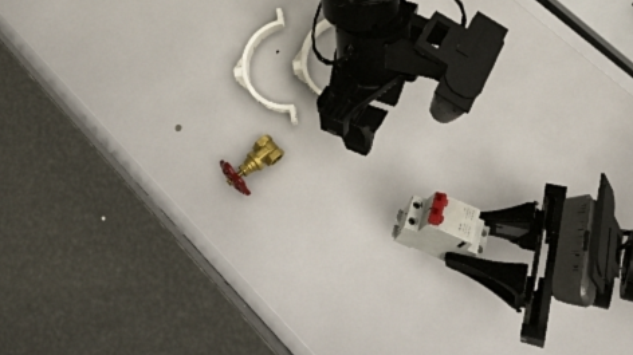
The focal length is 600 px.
- Before I do anything, I need to know how wide the white circuit breaker located at (423, 228) is.
(A) 17.9 cm (B) 8.6 cm
- (B) 8.6 cm
